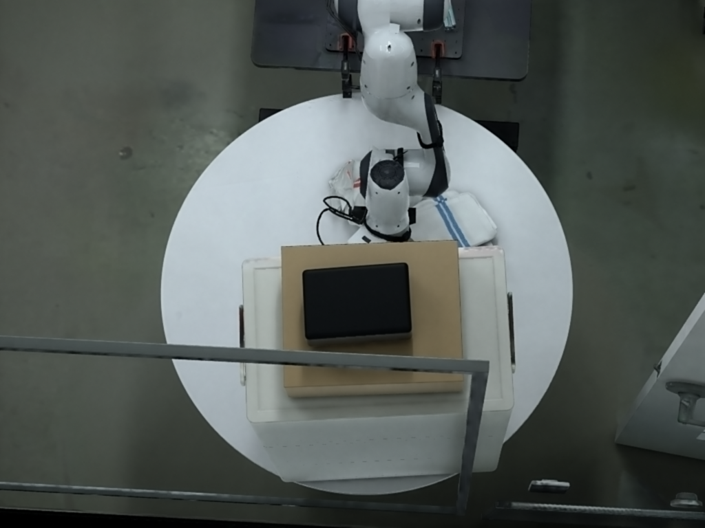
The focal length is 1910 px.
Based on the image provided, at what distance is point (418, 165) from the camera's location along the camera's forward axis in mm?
3840

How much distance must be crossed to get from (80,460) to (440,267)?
6.232ft

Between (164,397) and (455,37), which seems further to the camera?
(164,397)

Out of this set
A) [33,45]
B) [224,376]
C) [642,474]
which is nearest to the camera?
[224,376]

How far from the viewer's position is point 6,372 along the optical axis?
4.978m

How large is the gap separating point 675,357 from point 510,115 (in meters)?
1.553

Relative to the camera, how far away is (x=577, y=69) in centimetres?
509.8

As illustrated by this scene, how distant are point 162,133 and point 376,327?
204.1 centimetres

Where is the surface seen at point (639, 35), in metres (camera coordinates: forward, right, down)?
(5.112, 0.769, -0.614)

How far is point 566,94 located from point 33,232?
4.807ft

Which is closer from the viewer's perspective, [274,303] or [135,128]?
[274,303]

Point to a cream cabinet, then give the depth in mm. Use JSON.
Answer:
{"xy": [291, 475], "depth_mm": 4023}

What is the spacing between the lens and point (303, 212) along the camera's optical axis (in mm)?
4273

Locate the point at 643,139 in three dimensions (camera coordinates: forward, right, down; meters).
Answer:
(5.046, 0.769, -0.329)

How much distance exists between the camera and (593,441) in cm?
487.0

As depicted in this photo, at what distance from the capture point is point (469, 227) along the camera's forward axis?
4198 mm

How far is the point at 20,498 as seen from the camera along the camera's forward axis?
16.079ft

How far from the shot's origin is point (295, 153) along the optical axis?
4.305m
